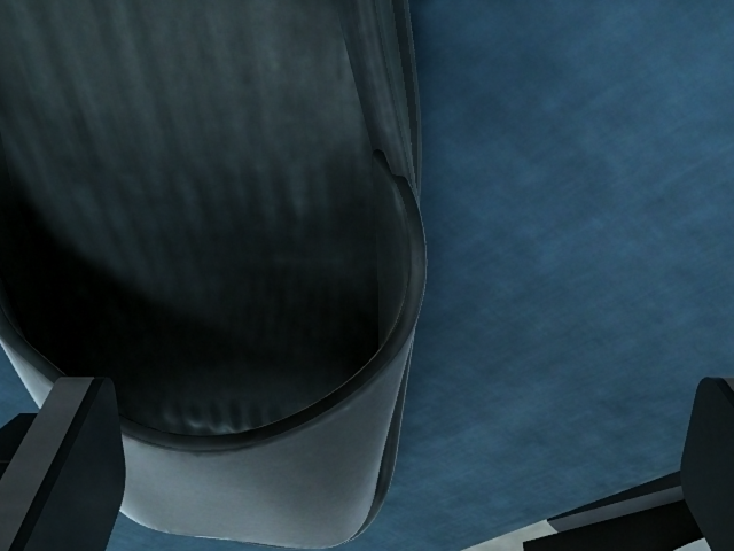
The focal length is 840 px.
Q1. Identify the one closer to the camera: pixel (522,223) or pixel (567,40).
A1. pixel (567,40)

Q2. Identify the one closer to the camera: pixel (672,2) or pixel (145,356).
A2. pixel (672,2)

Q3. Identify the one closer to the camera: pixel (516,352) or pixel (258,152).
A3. pixel (258,152)

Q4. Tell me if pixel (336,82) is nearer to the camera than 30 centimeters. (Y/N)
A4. Y

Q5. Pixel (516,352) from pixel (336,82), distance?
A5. about 11 centimeters

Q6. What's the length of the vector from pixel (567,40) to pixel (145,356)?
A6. about 14 centimeters

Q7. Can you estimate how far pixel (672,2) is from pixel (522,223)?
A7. about 6 centimeters

